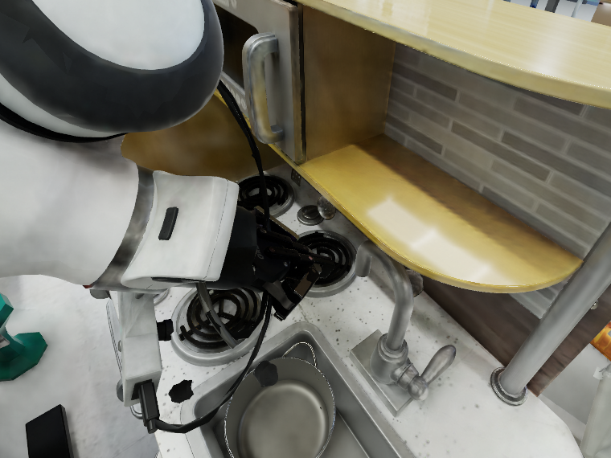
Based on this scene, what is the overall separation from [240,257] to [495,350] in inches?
15.12

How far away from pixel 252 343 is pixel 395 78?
390mm

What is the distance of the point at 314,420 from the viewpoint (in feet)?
1.67

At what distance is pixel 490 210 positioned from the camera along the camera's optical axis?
1.075 ft

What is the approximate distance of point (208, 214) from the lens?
22.2cm

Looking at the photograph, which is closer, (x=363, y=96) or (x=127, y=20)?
(x=127, y=20)

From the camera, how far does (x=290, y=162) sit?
400 millimetres

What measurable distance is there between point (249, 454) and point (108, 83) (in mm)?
476

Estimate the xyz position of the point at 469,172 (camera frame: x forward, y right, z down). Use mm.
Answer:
(346, 178, -62)

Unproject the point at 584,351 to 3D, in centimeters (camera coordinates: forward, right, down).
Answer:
(103.4, 88.4, 37.9)

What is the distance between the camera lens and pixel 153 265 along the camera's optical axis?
23.2 cm

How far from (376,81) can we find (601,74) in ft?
0.86

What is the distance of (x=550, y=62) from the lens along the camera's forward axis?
0.15m

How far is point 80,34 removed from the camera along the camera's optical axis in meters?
0.14

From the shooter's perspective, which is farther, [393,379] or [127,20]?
[393,379]

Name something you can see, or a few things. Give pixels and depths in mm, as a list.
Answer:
- faucet (397, 275): 354 mm
- pot (297, 411): 518 mm

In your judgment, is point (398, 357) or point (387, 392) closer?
point (398, 357)

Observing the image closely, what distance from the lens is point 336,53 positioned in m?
0.32
